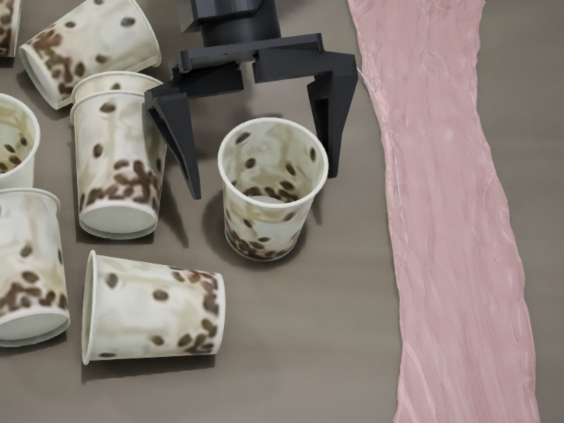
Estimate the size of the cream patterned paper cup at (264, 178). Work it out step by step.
Actual size ≈ 10.8 cm
Endpoints: (232, 247), (292, 121)
Size in the image = √((292 - 232)² + (247 - 121)²) = 140 px
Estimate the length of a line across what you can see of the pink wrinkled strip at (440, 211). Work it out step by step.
Actual size ≈ 9.7 cm
Endpoints: (387, 217), (507, 204)
Size in the image = √((507 - 387)² + (217 - 204)²) = 121 px
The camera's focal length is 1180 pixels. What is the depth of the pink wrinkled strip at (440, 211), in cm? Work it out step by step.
Depth = focal length × actual size / size in the image = 1180 × 9.7 / 121 = 94.6 cm
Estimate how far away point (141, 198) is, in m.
0.845
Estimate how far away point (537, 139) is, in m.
0.984
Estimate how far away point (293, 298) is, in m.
0.874
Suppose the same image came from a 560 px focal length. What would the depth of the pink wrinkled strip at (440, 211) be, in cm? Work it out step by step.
Depth = focal length × actual size / size in the image = 560 × 9.7 / 121 = 44.9 cm
